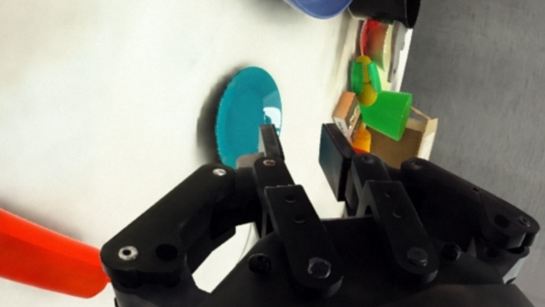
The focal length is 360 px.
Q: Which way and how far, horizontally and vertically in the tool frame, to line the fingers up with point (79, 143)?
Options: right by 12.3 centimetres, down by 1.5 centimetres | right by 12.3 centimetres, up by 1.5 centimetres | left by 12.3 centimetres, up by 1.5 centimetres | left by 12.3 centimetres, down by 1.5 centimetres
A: left by 12.3 centimetres, down by 1.5 centimetres
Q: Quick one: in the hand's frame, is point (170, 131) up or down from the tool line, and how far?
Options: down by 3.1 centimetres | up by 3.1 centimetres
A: down by 3.1 centimetres
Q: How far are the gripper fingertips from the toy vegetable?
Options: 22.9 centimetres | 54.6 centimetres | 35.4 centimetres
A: 35.4 centimetres
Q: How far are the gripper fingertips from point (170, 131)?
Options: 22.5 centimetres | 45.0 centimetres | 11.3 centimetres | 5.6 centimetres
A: 11.3 centimetres
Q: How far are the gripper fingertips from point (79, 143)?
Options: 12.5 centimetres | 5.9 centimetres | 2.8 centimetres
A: 12.5 centimetres
